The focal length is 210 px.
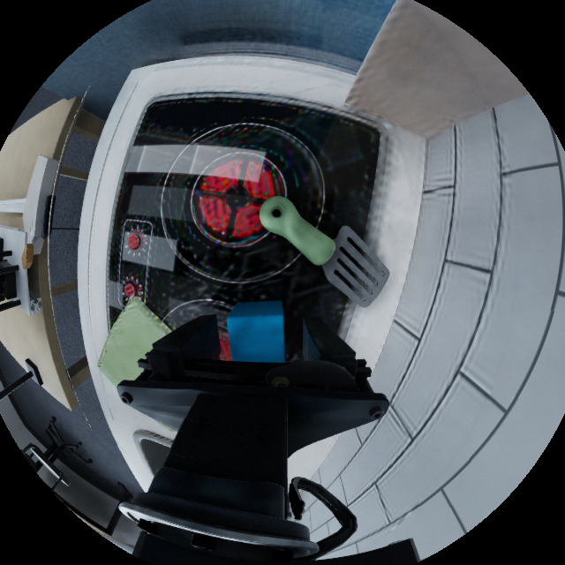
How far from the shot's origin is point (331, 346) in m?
0.078

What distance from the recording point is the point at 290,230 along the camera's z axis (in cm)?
11.3

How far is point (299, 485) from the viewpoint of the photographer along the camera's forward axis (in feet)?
0.158

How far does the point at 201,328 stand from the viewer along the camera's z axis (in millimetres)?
98

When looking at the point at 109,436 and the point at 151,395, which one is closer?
the point at 151,395

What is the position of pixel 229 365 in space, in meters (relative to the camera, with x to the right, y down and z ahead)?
(-0.022, 0.035, 0.082)

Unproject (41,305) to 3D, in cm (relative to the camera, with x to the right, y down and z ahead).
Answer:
(-34.0, 3.2, 16.3)

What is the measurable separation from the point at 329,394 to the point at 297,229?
0.082 m

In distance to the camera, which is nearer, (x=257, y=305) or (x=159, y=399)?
(x=159, y=399)

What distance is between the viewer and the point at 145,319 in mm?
136

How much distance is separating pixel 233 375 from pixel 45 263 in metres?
0.327

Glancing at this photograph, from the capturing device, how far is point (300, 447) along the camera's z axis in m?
0.064

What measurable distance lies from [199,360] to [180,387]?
0.025 meters

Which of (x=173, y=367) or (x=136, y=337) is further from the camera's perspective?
(x=136, y=337)

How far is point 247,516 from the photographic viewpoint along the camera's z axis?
18 millimetres

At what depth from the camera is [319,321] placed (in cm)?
10.9

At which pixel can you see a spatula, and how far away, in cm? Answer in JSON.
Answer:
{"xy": [294, 222], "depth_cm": 11.2}
